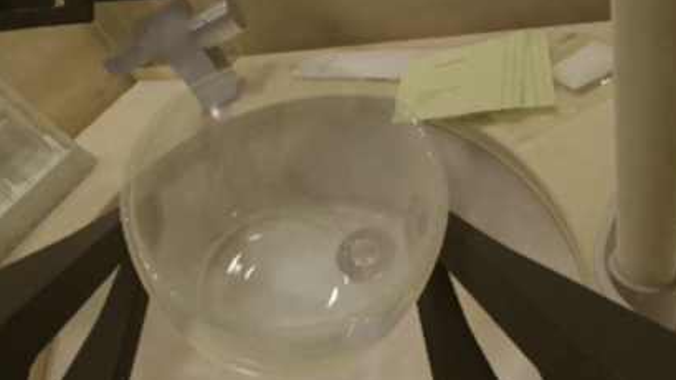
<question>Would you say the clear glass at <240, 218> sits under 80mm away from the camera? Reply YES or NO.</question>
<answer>NO</answer>
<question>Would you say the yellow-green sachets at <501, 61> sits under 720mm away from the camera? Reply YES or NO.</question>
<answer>YES</answer>
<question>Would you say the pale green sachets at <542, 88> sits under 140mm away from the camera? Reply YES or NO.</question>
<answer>NO</answer>
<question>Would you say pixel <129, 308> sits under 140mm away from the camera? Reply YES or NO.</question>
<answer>YES</answer>
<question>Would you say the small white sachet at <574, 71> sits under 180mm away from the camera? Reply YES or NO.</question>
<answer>NO</answer>
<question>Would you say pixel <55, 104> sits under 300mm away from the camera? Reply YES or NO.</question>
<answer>NO</answer>
